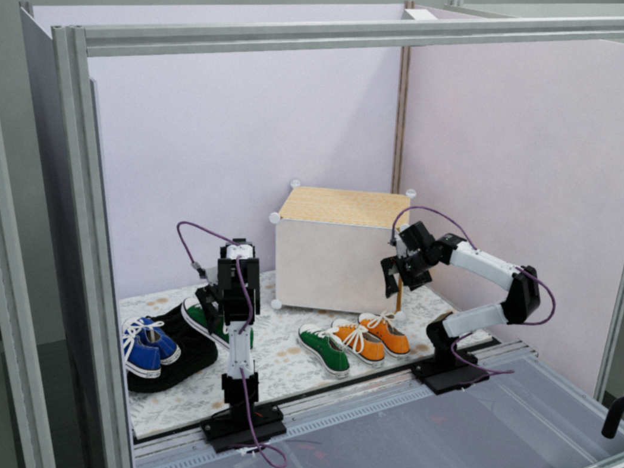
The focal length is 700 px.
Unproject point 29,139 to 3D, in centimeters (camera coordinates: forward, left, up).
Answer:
(308.7, 122.5, 41.0)

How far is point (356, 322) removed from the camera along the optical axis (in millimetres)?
2225

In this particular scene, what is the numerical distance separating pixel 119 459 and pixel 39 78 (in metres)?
0.946

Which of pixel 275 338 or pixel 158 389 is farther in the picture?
pixel 275 338

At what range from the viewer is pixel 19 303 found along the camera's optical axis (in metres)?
1.059

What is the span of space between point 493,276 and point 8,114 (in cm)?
223.5

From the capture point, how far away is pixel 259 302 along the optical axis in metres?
1.513

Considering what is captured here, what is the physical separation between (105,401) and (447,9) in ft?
6.011

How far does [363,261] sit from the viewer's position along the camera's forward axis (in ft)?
7.111

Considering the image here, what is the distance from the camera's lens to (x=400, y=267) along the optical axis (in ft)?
6.418

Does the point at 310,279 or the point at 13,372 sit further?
the point at 310,279

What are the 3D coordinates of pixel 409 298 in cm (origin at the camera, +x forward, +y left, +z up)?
(237.8, -33.5, -22.3)

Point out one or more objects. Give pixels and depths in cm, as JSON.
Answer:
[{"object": "blue shoe", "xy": [139, 363], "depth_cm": 180.7}, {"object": "orange shoe", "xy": [376, 323], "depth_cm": 209.4}, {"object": "green shoe", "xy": [309, 337], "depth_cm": 205.4}]

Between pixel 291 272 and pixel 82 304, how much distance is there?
0.741 m

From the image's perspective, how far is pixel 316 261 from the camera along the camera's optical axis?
7.204 feet

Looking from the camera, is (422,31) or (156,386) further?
(156,386)

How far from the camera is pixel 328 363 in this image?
1946 mm

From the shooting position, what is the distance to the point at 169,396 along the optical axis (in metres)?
1.847
